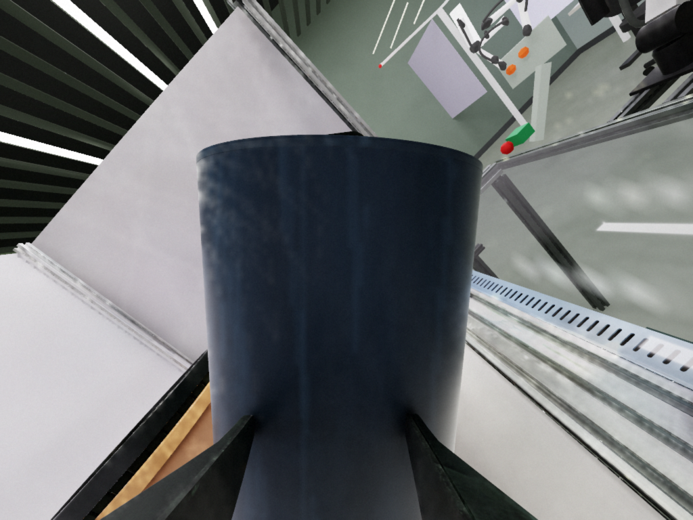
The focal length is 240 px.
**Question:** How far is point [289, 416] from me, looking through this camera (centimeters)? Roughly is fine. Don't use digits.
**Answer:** thirteen centimetres

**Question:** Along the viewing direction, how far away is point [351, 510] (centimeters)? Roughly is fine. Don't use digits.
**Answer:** fourteen centimetres

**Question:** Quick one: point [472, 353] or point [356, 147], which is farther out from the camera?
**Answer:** point [472, 353]

